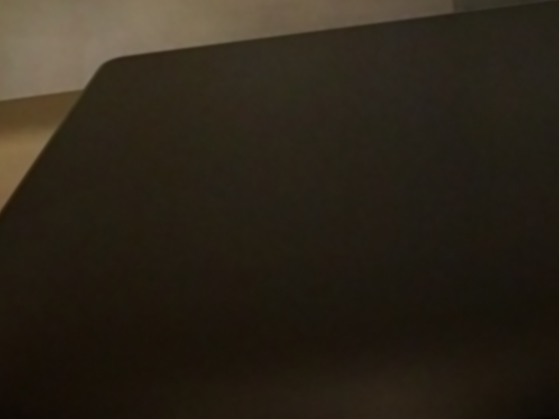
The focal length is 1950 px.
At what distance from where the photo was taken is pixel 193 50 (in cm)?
48.3

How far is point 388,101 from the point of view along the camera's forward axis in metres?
0.42

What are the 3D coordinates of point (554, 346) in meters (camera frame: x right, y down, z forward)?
(0.042, 0.021, 0.299)

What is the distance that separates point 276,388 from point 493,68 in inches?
5.82

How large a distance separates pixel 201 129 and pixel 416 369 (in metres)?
0.14

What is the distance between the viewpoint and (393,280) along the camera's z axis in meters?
0.33

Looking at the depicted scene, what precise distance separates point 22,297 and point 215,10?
21.7 cm

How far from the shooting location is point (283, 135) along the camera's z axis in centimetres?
41.2

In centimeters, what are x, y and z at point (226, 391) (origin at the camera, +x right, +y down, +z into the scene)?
(-0.8, 2.8, 30.4)

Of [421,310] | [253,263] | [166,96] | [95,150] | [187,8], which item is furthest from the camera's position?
[187,8]

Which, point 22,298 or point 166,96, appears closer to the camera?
point 22,298

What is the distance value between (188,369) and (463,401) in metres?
0.05

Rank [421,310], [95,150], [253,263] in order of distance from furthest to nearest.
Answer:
[95,150] > [253,263] > [421,310]

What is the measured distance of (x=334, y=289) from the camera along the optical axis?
0.33m

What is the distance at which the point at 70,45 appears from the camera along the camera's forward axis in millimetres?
565

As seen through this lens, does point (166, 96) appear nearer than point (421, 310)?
No

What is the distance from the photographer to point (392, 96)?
0.42 meters

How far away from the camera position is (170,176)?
1.314 feet

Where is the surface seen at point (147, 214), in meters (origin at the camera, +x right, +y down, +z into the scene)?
(-0.026, 0.001, 0.383)

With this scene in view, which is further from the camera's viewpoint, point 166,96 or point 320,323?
point 166,96

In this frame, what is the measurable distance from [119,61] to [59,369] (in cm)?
17.5

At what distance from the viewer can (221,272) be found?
349 millimetres

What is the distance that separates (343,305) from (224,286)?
2.6 cm
